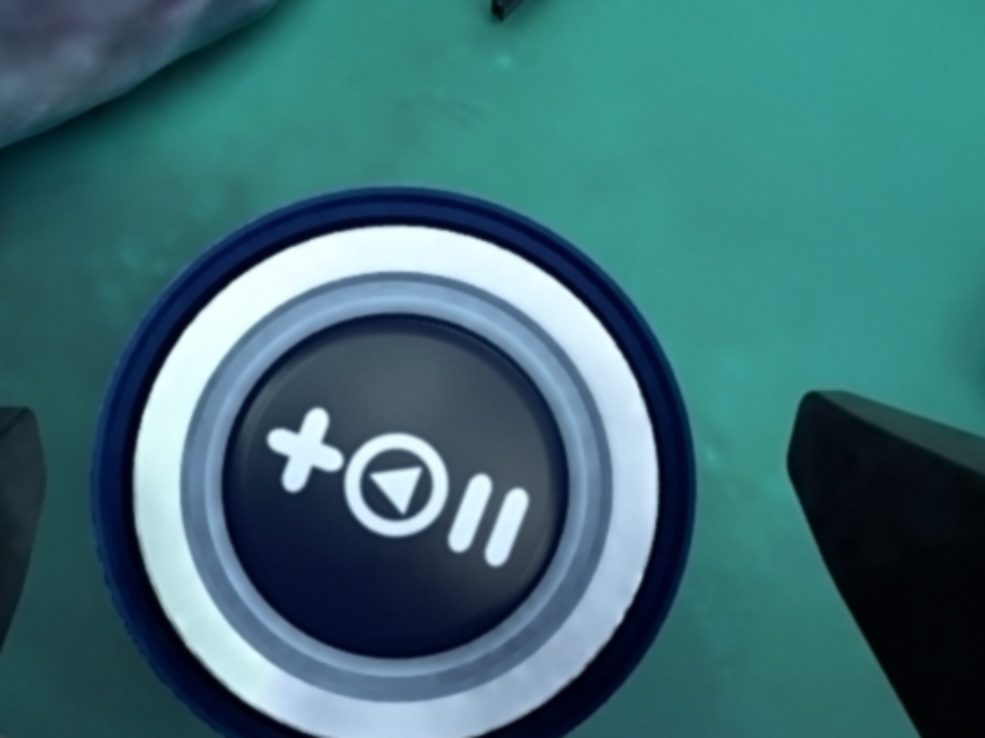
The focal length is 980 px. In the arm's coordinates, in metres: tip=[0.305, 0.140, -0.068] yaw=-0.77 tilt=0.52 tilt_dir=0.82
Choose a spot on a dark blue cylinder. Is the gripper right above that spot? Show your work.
Dark blue cylinder: at (497, 470)
Going straight down, the gripper lands at: (408, 444)
Gap right in the picture ≈ 0.013 m
Gap up in the picture ≈ -0.004 m
Picture right, in the arm's axes = (cos(yaw), sin(yaw)) = (cos(-0.77), sin(-0.77)) = (0.718, -0.696)
Picture up, in the arm's axes = (-sin(yaw), cos(yaw)) = (0.696, 0.718)
Move = gap right × picture right + gap up × picture up = 0.013 × (0.718, -0.696) + (-0.004) × (0.696, 0.718) = (0.007, -0.012) m
Goal = tip + move = (0.305, 0.140) + (0.007, -0.012) = (0.312, 0.128) m
Distance to move = √(0.007² + (-0.012)²) = 0.014 m
Lined up (within 0.02 m)? 0.014 < 0.02, so yes
